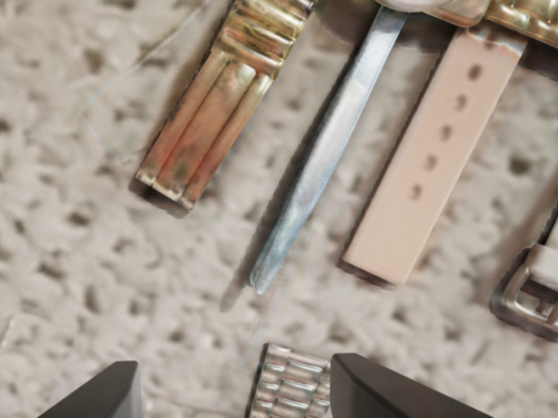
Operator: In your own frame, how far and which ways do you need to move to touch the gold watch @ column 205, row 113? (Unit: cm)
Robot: Looks like 0.4 centimeters to the left, 4.3 centimeters up and 5.0 centimeters forward.
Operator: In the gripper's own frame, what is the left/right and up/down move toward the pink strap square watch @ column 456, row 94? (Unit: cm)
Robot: Aligning the claw with the pink strap square watch @ column 456, row 94 in gripper coordinates takes 5.7 centimeters to the right and 4.8 centimeters up.
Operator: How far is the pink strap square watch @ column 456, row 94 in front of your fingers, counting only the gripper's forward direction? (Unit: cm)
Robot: It's 5.2 centimeters.
